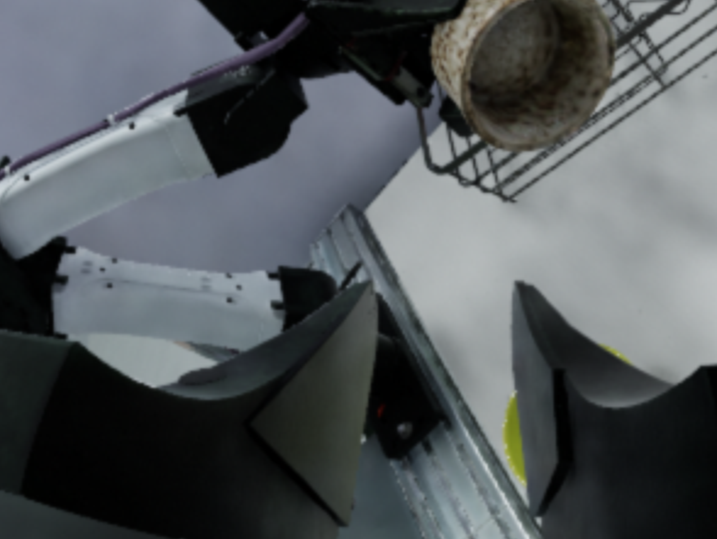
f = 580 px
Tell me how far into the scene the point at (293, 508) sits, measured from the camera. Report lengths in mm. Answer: about 93 mm
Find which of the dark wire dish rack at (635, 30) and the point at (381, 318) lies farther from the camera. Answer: the point at (381, 318)
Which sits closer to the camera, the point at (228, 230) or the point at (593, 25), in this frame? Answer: the point at (593, 25)
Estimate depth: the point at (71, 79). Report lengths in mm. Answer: about 636 mm
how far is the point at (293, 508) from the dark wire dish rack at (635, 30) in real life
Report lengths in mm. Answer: about 429 mm
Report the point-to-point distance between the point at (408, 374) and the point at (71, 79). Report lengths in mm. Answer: about 525 mm
